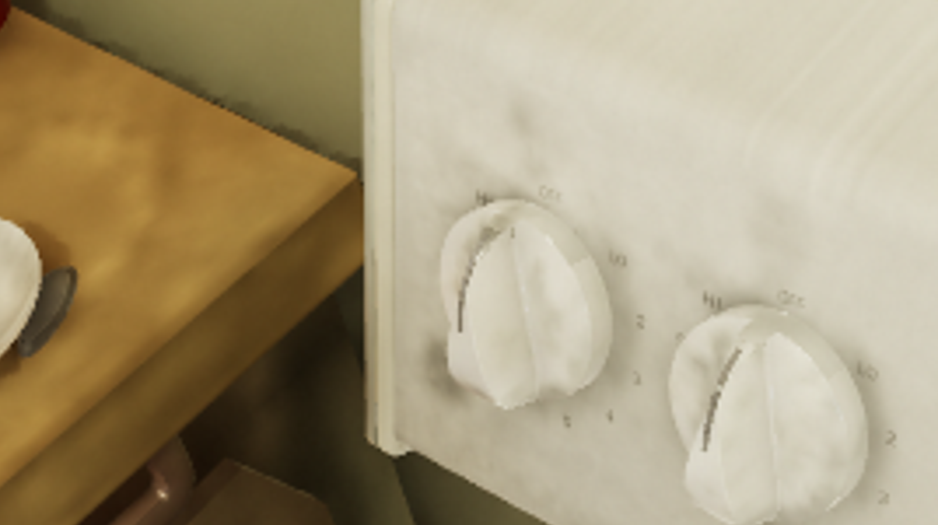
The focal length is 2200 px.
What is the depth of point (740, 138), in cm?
48.3
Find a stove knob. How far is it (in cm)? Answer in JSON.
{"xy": [519, 334], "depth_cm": 53.4}
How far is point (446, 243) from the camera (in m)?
0.548
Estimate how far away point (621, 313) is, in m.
0.529
